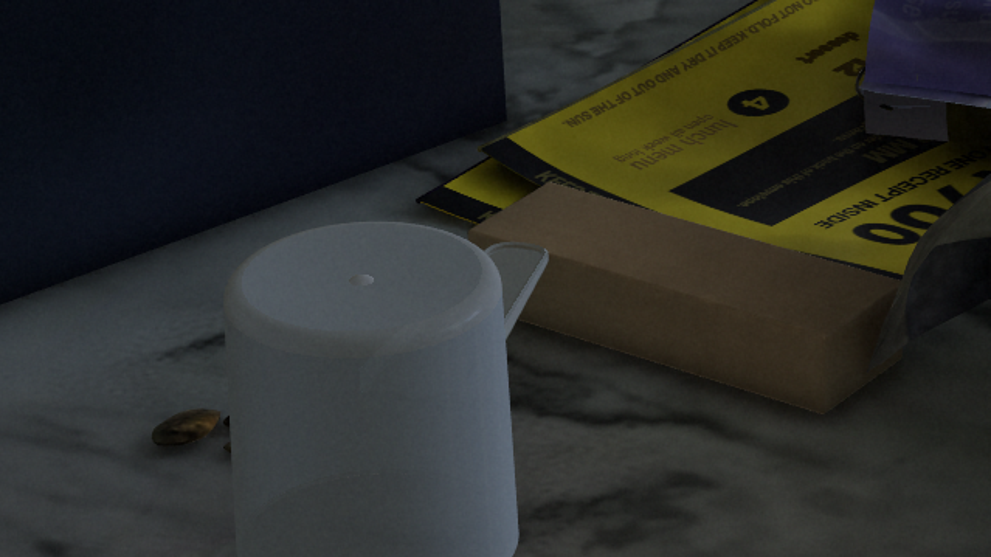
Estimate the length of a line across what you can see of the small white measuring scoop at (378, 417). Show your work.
Physical size ≈ 4.5 cm
Endpoints: (228, 402), (511, 432)
Size in pixels = √((511 − 228)² + (432 − 402)²) = 285 px
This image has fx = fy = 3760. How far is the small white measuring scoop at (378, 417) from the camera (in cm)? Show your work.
Depth = focal length × physical size / size in pixels = 3760 × 4.5 / 285 = 59.4 cm
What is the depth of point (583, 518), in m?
0.610
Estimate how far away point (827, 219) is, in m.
0.688
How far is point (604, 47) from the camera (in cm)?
77.4
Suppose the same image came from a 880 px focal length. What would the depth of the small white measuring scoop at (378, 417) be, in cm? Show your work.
Depth = focal length × physical size / size in pixels = 880 × 4.5 / 285 = 13.9 cm
